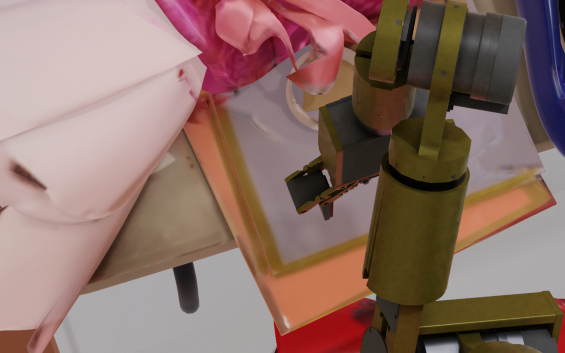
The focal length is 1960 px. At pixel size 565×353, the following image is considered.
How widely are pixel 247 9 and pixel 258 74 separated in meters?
0.083

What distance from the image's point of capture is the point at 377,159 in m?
1.577

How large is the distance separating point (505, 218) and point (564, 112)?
0.116 m

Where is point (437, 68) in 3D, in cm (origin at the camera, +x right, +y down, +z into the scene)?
(10.8, -7.5, 136.3)

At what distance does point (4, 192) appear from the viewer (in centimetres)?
181.5

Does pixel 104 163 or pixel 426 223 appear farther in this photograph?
pixel 104 163

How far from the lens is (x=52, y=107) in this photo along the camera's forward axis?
1.782 meters

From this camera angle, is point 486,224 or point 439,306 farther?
point 486,224

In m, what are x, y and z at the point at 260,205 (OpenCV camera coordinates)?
(-0.021, 0.028, 1.864)

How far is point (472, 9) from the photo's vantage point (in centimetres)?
192.8

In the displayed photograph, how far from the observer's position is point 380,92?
1.433m

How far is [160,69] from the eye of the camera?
1795mm

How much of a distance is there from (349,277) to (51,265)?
0.280 metres

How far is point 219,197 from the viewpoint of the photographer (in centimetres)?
187.1

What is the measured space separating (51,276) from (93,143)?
0.132 metres

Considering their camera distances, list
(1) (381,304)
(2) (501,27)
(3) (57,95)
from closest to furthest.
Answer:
(2) (501,27) → (1) (381,304) → (3) (57,95)

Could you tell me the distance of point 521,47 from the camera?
1.359 m
